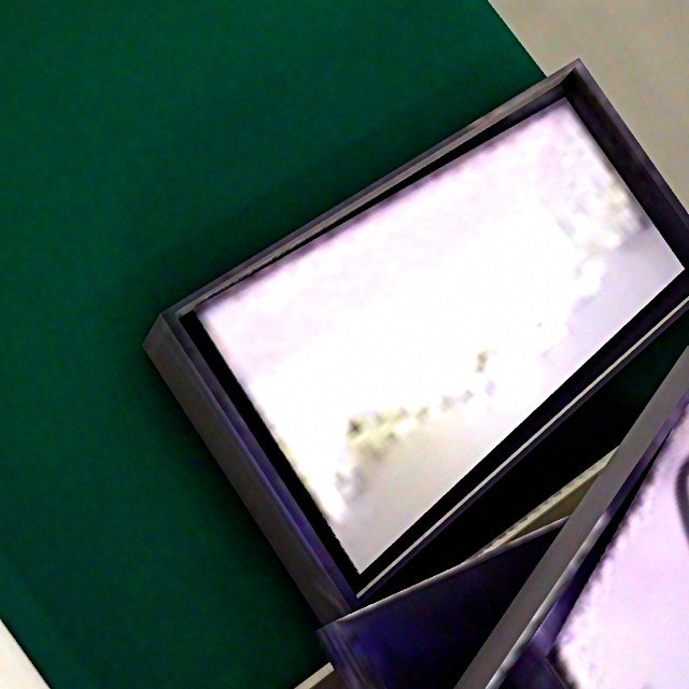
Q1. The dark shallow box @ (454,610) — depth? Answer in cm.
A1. 41.5 centimeters.

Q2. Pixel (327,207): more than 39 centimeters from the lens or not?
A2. Yes.

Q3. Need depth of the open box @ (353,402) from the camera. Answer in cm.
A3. 46.2 centimeters.

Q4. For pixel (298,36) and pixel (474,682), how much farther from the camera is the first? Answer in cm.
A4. 13.0 centimeters.

